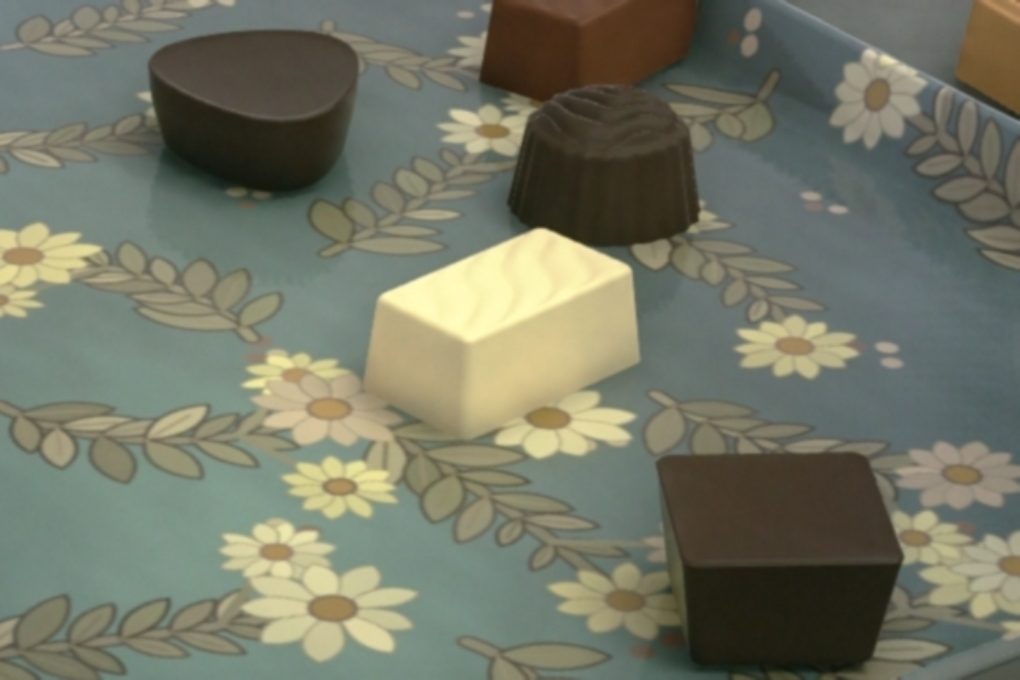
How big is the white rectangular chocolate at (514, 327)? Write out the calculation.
Physical size ≈ 4.0 cm
Opposite edges: (367, 391), (632, 278)
Size in pixels = √((632 - 367)² + (391 - 278)²) = 288 px
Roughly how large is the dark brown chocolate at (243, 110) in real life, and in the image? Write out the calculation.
Physical size ≈ 3.1 cm
Opposite edges: (154, 110), (354, 110)
Size in pixels = 354 - 154 = 200 px
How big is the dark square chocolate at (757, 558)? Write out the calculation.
Physical size ≈ 3.0 cm
Opposite edges: (667, 560), (904, 556)
Size in pixels = √((904 - 667)² + (560 - 556)²) = 237 px
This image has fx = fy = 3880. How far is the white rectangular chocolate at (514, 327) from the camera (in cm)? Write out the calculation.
Distance from the camera = focal length × physical size / size in pixels = 3880 × 4.0 / 288 = 53.9 cm
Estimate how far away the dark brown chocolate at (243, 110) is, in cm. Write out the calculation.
Distance from the camera = focal length × physical size / size in pixels = 3880 × 3.1 / 200 = 60.1 cm
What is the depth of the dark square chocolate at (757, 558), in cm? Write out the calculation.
Distance from the camera = focal length × physical size / size in pixels = 3880 × 3.0 / 237 = 49.1 cm
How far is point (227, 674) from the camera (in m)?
0.468
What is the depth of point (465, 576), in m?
0.490
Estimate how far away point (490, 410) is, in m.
0.523
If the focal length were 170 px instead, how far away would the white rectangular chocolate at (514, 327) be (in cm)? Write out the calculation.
Distance from the camera = focal length × physical size / size in pixels = 170 × 4.0 / 288 = 2.4 cm
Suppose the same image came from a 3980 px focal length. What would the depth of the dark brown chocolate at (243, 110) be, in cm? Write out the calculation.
Distance from the camera = focal length × physical size / size in pixels = 3980 × 3.1 / 200 = 61.7 cm
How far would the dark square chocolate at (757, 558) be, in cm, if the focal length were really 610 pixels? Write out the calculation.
Distance from the camera = focal length × physical size / size in pixels = 610 × 3.0 / 237 = 7.7 cm
